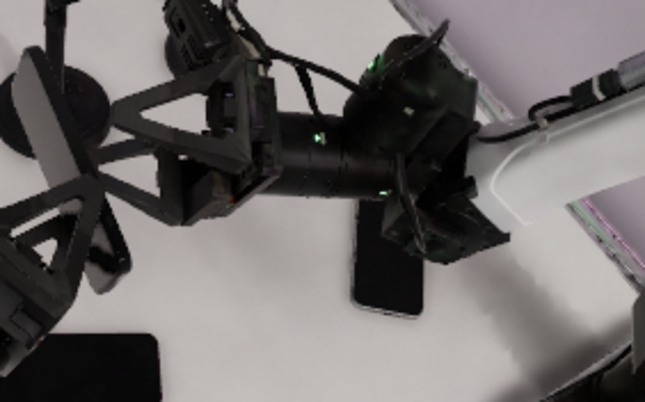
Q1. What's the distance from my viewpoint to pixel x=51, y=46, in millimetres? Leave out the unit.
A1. 775

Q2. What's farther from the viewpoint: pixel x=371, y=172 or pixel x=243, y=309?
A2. pixel x=243, y=309

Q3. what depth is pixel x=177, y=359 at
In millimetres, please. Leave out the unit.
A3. 751

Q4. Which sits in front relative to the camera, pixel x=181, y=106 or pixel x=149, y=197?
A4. pixel x=149, y=197

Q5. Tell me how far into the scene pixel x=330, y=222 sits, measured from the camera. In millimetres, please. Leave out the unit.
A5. 878

